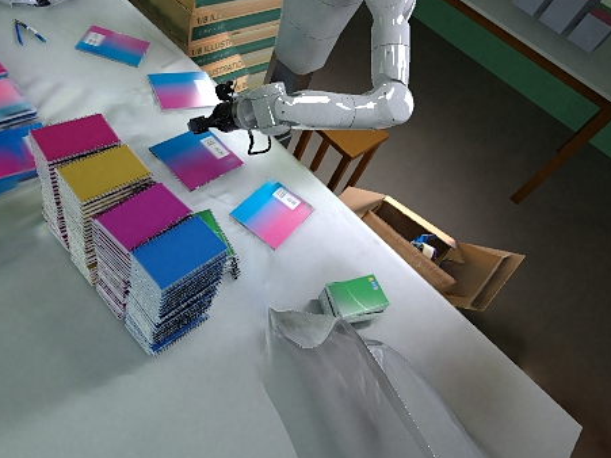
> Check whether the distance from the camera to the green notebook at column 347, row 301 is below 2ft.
No.
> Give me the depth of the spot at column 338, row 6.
3.9ft.
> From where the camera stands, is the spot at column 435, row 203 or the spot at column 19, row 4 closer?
The spot at column 19, row 4.
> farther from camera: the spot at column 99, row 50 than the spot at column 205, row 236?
Yes.
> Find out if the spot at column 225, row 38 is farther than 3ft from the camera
Yes.
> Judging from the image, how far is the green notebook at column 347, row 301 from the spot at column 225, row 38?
4.2ft.
